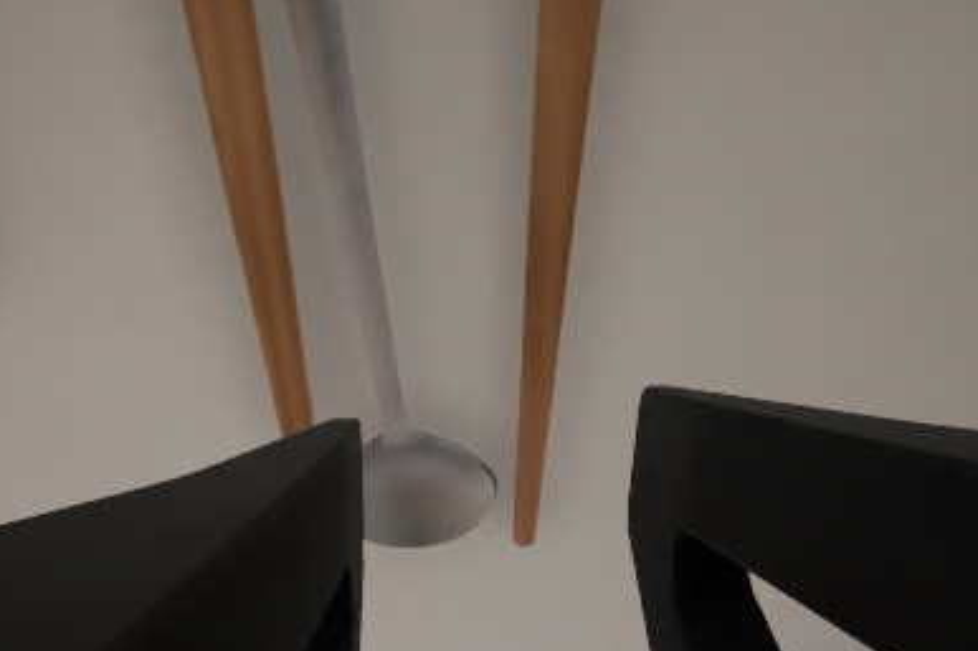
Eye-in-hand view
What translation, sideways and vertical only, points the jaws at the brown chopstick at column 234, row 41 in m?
0.028 meters to the left, then 0.033 meters up
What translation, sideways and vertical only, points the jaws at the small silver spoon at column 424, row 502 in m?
0.006 meters to the left, then 0.056 meters down
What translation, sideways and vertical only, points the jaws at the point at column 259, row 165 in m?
0.027 meters to the left, then 0.017 meters up
